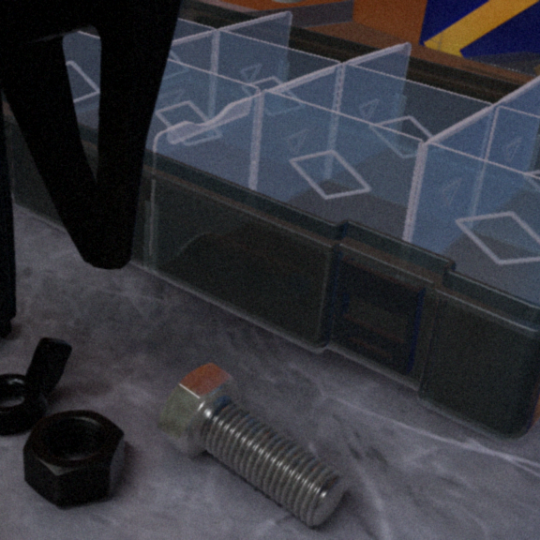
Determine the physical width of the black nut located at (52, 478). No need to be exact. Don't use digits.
three centimetres
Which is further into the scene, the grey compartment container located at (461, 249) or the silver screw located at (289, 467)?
the grey compartment container
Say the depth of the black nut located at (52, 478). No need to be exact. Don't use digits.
twenty-two centimetres
